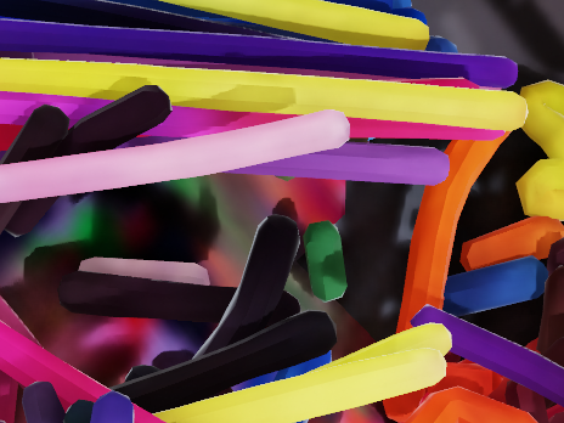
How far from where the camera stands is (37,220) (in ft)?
1.592

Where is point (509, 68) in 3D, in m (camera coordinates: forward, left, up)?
(0.504, -0.036, 0.023)

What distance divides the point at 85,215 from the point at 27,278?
14mm

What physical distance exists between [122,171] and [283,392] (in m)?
0.042

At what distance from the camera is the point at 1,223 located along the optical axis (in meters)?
0.482

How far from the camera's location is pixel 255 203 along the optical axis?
0.537 m

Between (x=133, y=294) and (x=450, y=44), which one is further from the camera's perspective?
(x=450, y=44)

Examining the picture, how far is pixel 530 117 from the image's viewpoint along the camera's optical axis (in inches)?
21.58

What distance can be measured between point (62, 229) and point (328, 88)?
0.165ft

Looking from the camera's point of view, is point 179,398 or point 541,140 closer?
point 179,398

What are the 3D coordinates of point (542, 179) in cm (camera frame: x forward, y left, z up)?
(54.1, -4.4, 0.5)

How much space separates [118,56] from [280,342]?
5.5 cm

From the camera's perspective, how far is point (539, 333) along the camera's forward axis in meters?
0.536

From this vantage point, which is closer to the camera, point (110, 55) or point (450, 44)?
point (110, 55)

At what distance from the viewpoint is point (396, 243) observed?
551mm

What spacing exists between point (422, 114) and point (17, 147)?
0.202 ft

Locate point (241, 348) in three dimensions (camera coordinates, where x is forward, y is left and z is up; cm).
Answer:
(47.1, 0.6, -2.0)

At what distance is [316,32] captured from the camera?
19.92 inches

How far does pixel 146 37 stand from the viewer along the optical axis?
19.16 inches

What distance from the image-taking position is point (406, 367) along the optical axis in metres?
0.455

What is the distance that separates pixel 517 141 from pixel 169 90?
9.5 cm
